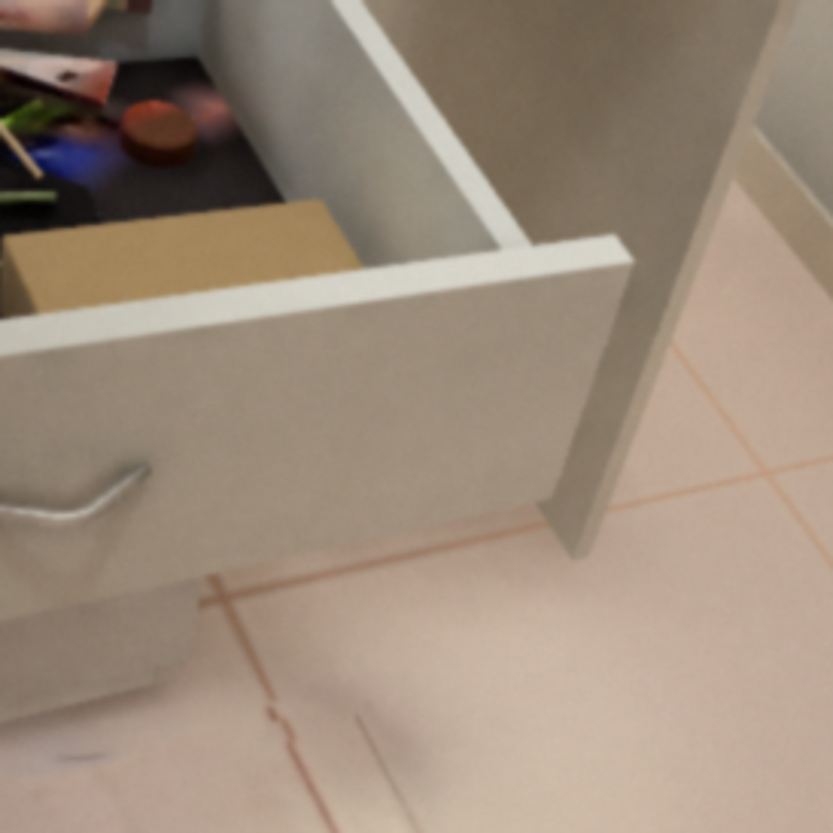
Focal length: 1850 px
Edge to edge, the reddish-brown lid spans 38 mm.
